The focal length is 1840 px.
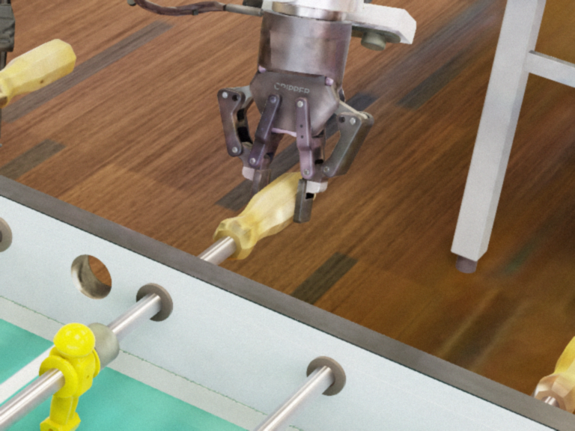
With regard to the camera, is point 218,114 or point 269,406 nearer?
point 269,406

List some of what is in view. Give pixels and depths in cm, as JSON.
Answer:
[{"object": "foosball stick", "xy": [101, 347], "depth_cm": 132.4}]

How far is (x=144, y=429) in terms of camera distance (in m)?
1.392

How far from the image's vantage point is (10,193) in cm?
144.9

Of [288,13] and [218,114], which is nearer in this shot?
[288,13]

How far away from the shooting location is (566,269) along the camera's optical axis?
126.94 inches

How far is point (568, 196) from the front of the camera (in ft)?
11.367

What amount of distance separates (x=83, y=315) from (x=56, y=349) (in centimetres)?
14.9

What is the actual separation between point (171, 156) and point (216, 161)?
84mm

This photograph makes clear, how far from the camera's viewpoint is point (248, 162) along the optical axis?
1.567m

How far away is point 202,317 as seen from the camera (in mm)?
1395

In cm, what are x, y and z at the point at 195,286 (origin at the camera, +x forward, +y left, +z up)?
(138.7, 6.9, -5.4)

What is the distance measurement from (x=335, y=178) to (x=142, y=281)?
78.35 inches

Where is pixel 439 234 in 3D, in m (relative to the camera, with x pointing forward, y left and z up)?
(3.263, -0.270, -0.034)

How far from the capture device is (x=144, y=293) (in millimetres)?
1409

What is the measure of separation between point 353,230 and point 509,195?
0.365 metres

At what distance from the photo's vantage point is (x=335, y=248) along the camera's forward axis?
316.4cm

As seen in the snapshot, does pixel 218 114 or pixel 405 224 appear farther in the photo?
pixel 218 114
